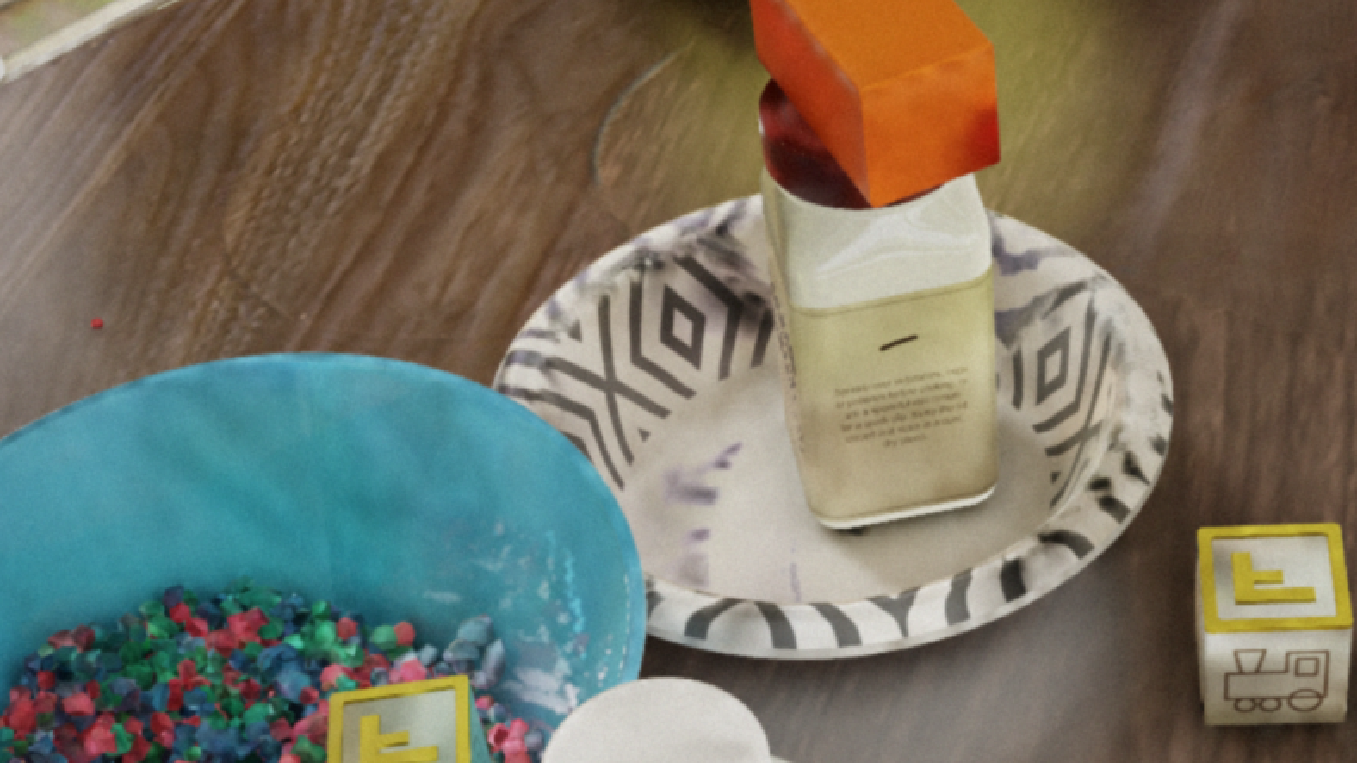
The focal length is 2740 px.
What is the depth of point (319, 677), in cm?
60.9
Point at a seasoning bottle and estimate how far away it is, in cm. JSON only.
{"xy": [882, 398], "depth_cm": 60.0}
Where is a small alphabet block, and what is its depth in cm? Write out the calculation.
Pixel: (1256, 615)
Edges: (1271, 525), (1276, 723)
Apparent size = sqrt((1276 - 1271)**2 + (723 - 525)**2) = 198 px
Physical size ~ 4.2 cm
Distance from the camera = focal length * physical size / apparent size = 2740 * 4.2 / 198 = 58.1 cm
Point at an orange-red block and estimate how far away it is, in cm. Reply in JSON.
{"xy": [892, 33], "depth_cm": 53.4}
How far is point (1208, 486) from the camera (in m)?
0.630
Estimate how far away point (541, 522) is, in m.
0.581
